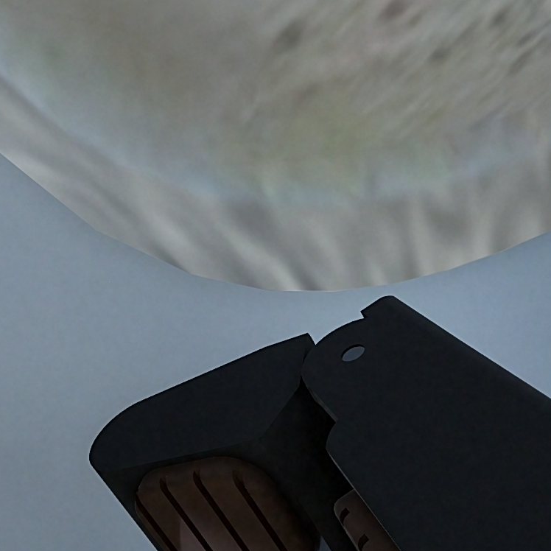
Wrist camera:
Farther one, the point at 309,219 or the point at 102,384? Answer in a sentence. Between the point at 309,219 and the point at 102,384, the one lying at greater depth is the point at 309,219.
Which sits in front relative to the camera, the point at 515,358 or the point at 342,55? Answer in a sentence. Comparing the point at 515,358 and the point at 342,55, the smaller distance from the camera belongs to the point at 342,55.
Can you measure the point at 372,293 to the point at 515,358? Answer in a sentence. A string stretched from the point at 372,293 to the point at 515,358 would measure 46 millimeters.
Give me the depth of the point at 313,130. Answer in a sentence. The point at 313,130 has a depth from the camera of 172 millimeters.
How far from the point at 102,384 is the point at 309,219? Answer in a sentence. The 3D distance between the point at 309,219 and the point at 102,384 comes to 81 millimeters.
